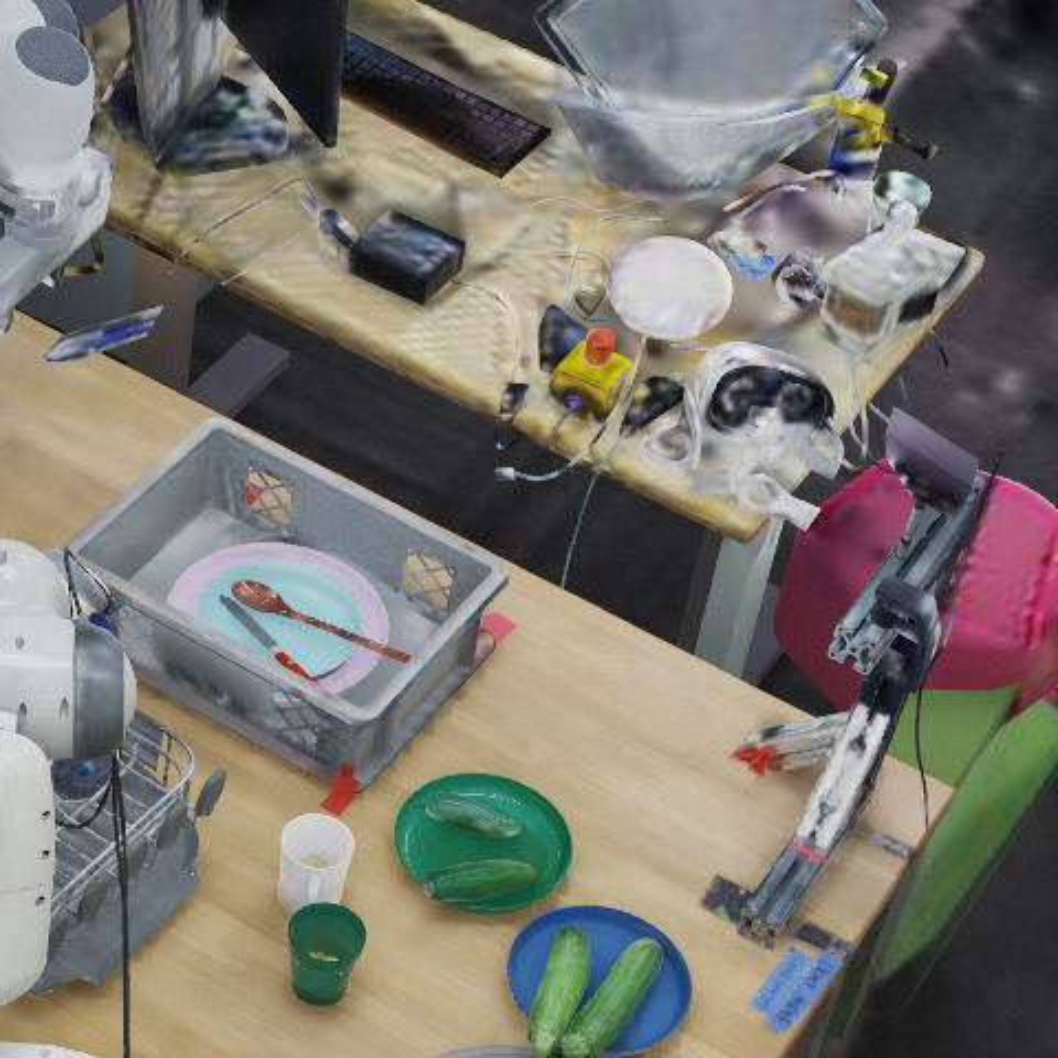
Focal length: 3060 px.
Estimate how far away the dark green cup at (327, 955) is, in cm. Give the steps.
Real span ≈ 10.2 cm
Opposite edges: (327, 902), (327, 1007)
Span in the image = 1007 - 902 = 105 px
Distance = focal length × real span / span in the image = 3060 × 10.2 / 105 = 297.3 cm
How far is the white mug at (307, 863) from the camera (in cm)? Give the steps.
Real span ≈ 6.8 cm
Opposite edges: (280, 862), (348, 866)
Span in the image = √((348 - 280)² + (866 - 862)²) = 68 px
Distance = focal length × real span / span in the image = 3060 × 6.8 / 68 = 306.0 cm
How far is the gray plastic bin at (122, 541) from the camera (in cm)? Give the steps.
Real span ≈ 42.3 cm
Opposite edges: (109, 504), (453, 694)
Span in the image = √((453 - 109)² + (694 - 504)²) = 393 px
Distance = focal length × real span / span in the image = 3060 × 42.3 / 393 = 329.4 cm
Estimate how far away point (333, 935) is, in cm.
298.8
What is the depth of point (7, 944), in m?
2.285
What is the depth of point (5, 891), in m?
2.275
